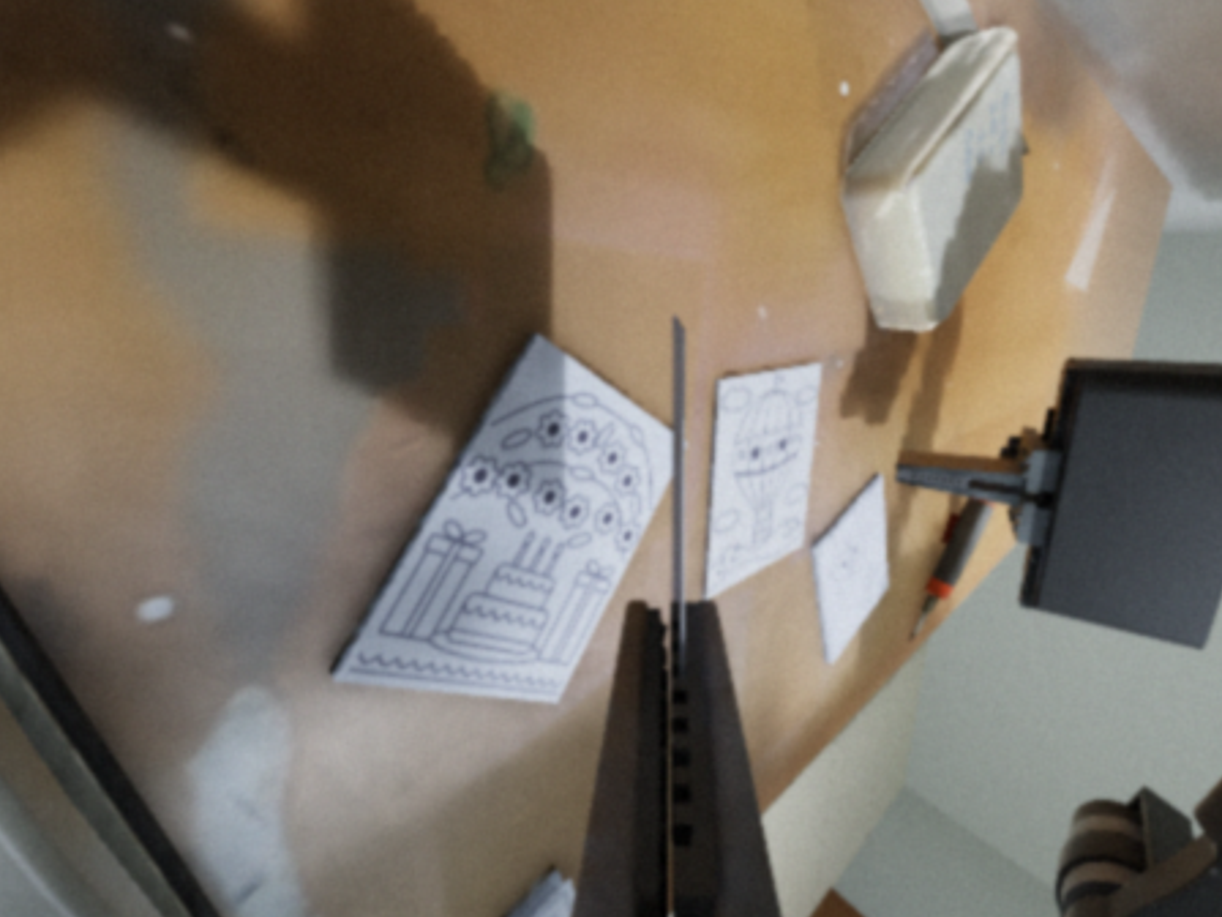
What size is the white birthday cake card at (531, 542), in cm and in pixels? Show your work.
Actual span: about 12.2 cm
Endpoints: (443, 692), (621, 393)
Span in the image = sqrt((621 - 443)^2 + (692 - 393)^2) = 348 px
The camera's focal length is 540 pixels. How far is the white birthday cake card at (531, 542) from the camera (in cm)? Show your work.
Distance = focal length * actual span / span in the image = 540 * 12.2 / 348 = 18.9 cm
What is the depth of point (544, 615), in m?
0.21
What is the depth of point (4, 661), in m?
0.11
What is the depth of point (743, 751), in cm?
6.3
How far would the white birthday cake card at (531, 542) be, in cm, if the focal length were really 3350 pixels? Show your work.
Distance = focal length * actual span / span in the image = 3350 * 12.2 / 348 = 117.4 cm
